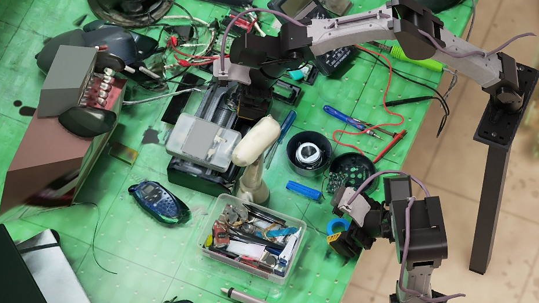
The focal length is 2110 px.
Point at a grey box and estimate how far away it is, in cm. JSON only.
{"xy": [76, 72], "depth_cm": 437.3}
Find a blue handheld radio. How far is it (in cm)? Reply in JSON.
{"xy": [173, 211], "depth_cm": 441.6}
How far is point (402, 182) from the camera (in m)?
4.242
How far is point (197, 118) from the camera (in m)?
4.447
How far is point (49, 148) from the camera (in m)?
4.361
